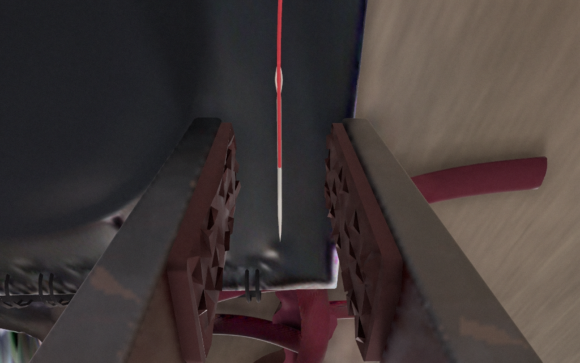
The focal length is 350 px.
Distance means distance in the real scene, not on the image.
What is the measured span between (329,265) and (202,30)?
65 millimetres

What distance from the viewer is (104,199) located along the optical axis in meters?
0.083

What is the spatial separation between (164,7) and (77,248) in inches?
2.52

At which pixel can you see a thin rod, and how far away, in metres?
(280, 181), 0.080 metres

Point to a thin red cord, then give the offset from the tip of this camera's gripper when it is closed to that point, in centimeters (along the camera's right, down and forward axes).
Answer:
(279, 7), offset (0.0, -2.6, -1.1)

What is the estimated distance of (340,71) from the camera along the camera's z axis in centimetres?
6.9

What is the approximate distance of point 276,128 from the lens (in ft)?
0.246

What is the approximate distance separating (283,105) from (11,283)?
0.292ft

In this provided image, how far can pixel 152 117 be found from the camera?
73mm

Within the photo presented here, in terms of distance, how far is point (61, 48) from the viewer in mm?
65

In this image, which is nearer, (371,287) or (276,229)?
(371,287)

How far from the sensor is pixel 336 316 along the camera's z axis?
0.114 meters

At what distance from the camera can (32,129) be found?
73mm

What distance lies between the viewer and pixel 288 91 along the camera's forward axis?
2.80 inches

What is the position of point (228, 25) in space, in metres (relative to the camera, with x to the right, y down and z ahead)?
(-0.011, -0.029, 0.064)

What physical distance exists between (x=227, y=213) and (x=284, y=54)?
3.2 centimetres

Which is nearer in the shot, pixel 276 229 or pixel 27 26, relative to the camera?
pixel 27 26

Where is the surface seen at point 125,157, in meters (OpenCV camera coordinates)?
(-0.036, -0.005, 0.077)

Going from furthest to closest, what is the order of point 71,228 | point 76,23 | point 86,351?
1. point 71,228
2. point 76,23
3. point 86,351
